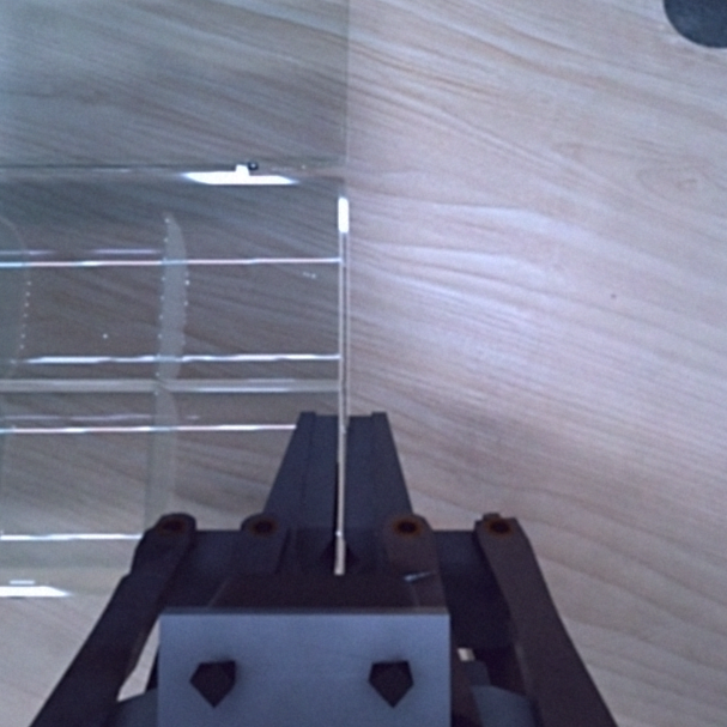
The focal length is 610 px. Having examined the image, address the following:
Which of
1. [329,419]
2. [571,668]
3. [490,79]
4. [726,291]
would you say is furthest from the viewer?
[490,79]

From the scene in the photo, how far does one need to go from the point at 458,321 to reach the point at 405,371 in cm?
3.3

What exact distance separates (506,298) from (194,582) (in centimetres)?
19.2

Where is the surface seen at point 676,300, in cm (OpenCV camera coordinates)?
(14.0, -2.8, 27.4)

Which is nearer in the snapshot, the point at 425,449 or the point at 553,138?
the point at 425,449

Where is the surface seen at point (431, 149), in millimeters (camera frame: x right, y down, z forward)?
(32, -101, 288)

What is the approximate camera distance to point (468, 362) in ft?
0.88

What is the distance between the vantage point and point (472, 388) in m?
0.27

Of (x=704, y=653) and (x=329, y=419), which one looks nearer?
(x=329, y=419)

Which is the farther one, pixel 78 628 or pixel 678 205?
pixel 678 205

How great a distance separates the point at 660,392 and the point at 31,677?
28.5 centimetres

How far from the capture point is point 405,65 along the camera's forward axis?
0.971 ft

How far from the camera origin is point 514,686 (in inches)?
4.96

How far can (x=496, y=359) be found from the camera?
26.9 centimetres

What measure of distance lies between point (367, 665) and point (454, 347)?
0.719 ft

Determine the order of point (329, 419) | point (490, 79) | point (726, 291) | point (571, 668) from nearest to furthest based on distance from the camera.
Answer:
point (571, 668) → point (329, 419) → point (726, 291) → point (490, 79)

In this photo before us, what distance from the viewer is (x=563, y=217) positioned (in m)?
0.28

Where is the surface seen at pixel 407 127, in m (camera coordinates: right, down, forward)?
(0.021, -0.112, 0.290)

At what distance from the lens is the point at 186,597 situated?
5.05 inches

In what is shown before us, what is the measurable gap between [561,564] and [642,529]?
0.122ft

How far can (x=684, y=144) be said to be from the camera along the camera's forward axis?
288 millimetres

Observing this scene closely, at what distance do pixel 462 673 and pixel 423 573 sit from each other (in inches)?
0.94

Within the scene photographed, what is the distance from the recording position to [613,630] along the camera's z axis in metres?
0.25
